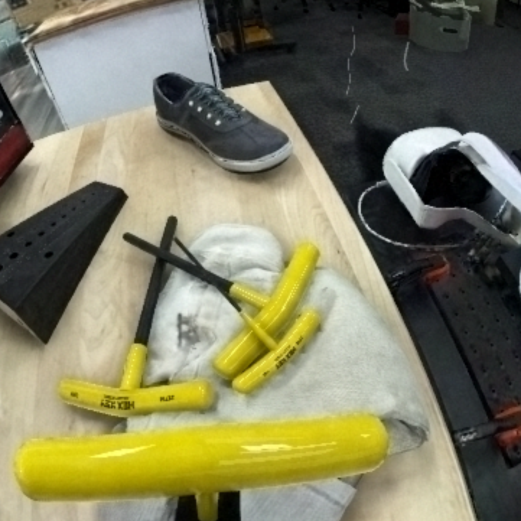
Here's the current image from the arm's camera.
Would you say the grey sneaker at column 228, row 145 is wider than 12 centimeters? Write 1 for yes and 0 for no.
0
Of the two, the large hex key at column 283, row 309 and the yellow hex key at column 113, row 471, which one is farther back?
the large hex key
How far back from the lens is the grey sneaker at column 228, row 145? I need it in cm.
41.6 centimeters
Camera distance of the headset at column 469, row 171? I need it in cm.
45.6 centimeters
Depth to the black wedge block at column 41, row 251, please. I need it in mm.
349 millimeters
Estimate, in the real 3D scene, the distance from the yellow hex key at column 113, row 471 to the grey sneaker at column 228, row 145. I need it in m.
0.390 meters
